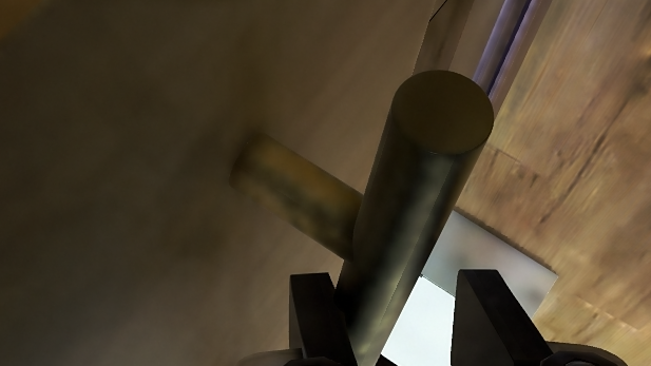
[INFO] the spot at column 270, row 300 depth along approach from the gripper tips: 51 millimetres.
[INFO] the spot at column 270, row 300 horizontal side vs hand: Left.
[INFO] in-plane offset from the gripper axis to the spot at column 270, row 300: Left by 20 millimetres and down by 18 millimetres.
